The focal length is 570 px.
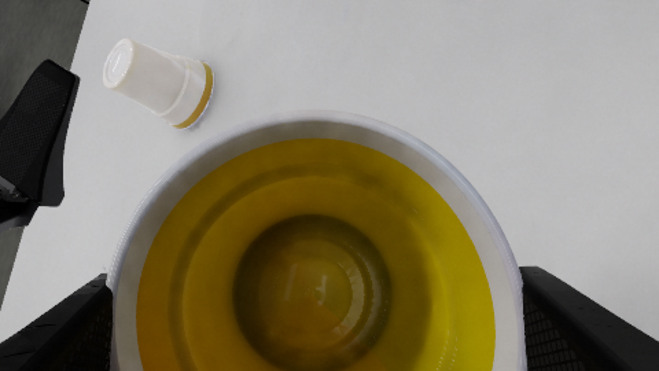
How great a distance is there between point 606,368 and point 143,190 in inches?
21.41

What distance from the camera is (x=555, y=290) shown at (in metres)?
0.093

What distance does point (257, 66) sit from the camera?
0.498m

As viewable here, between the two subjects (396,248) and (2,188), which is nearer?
(396,248)

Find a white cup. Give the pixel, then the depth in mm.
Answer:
(179, 105), 516 mm

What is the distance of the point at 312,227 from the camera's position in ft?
0.584

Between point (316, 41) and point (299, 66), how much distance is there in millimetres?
24

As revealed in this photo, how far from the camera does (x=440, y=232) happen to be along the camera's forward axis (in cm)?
12.1

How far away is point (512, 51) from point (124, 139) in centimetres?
43.5

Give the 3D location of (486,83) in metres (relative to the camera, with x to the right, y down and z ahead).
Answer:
(0.096, -0.062, 0.350)

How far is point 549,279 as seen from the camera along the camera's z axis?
9.7 cm

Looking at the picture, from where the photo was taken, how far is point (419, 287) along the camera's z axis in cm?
14.3

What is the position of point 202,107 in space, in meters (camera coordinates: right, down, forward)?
(-0.119, -0.073, 0.528)

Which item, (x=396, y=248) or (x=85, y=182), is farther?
(x=85, y=182)

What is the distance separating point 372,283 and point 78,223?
55.1 cm

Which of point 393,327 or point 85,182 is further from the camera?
point 85,182

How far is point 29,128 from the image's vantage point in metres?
0.296

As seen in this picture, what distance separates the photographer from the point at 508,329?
10.0cm
